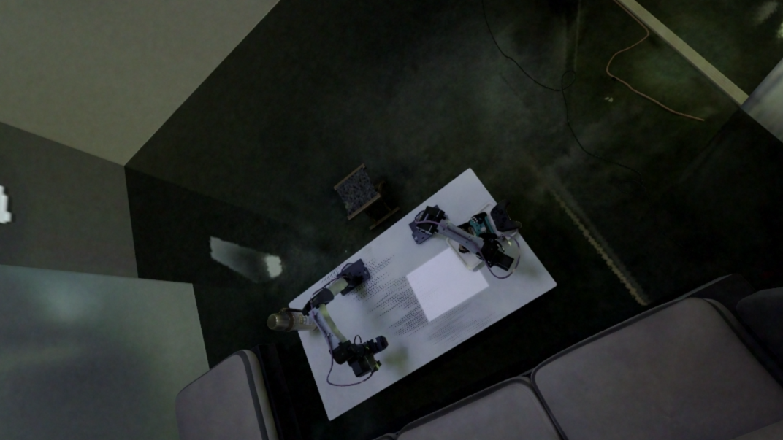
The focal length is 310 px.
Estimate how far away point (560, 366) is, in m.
1.270
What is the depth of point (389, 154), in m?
2.334
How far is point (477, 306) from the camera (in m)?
1.384
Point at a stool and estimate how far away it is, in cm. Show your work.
Position in the image: (355, 183)
Endpoints: (348, 175), (382, 222)
Apparent size = sqrt((382 - 348)**2 + (222 - 175)**2) = 58 px
Physical size ~ 40.1 cm
Distance = focal length * physical size / apparent size = 310 * 40.1 / 58 = 214.3 cm
